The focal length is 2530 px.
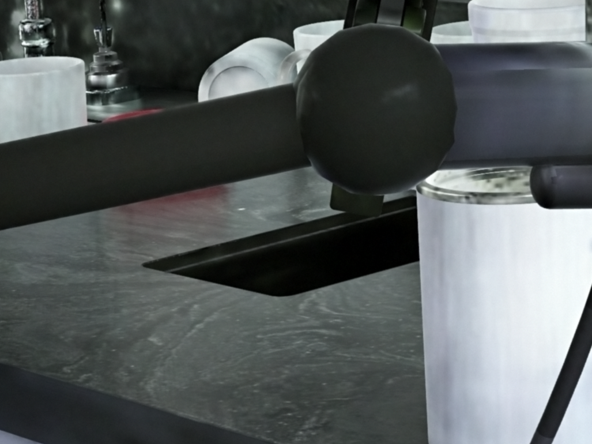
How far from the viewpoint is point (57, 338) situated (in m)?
1.415

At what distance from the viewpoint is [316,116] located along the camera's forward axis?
56.7cm

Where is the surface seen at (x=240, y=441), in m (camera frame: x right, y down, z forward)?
(-0.027, 0.106, 1.219)

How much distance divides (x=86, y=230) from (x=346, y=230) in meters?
0.174

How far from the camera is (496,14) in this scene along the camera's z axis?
1.431 m

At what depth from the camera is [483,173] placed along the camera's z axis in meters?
1.174

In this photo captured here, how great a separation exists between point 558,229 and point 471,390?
0.273 ft

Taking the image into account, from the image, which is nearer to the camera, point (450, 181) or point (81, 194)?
point (81, 194)

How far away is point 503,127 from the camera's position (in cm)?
58.0

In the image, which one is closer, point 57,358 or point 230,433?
point 230,433

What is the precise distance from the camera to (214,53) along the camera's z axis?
2.169m

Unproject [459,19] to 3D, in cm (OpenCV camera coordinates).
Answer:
(12.5, -15.4, 192.7)

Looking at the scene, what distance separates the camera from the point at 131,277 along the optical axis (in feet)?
5.072

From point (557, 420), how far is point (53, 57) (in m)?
1.299

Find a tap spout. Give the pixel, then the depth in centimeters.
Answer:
(33, 9), 224.7 centimeters

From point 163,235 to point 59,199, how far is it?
1070 mm

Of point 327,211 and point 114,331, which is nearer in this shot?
point 114,331

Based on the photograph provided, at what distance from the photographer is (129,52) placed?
7.427 ft
